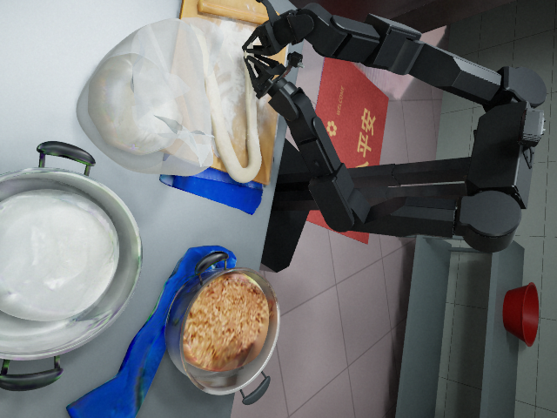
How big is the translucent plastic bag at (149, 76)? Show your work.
True size ≈ 27.8 cm
Edge pixels: (141, 173), (154, 22)
Size in the image = sqrt((154 - 141)^2 + (173 - 22)^2) = 152 px
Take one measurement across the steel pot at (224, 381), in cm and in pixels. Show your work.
True size ≈ 28.6 cm
Edge pixels: (205, 392), (244, 267)
Size in the image = sqrt((244 - 205)^2 + (392 - 267)^2) = 131 px
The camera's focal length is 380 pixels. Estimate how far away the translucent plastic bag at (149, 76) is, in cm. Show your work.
Distance from the camera = focal length * true size / size in the image = 380 * 27.8 / 152 = 69.5 cm
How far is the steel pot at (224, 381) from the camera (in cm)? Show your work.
Distance from the camera = focal length * true size / size in the image = 380 * 28.6 / 131 = 83.0 cm
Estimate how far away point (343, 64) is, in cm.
263.3
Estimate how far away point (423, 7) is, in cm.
240.1
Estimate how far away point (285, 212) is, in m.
1.878
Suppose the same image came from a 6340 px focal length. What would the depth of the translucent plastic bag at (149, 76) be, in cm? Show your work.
Distance from the camera = focal length * true size / size in the image = 6340 * 27.8 / 152 = 1159.6 cm
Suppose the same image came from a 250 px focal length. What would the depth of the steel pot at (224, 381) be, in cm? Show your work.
Distance from the camera = focal length * true size / size in the image = 250 * 28.6 / 131 = 54.6 cm
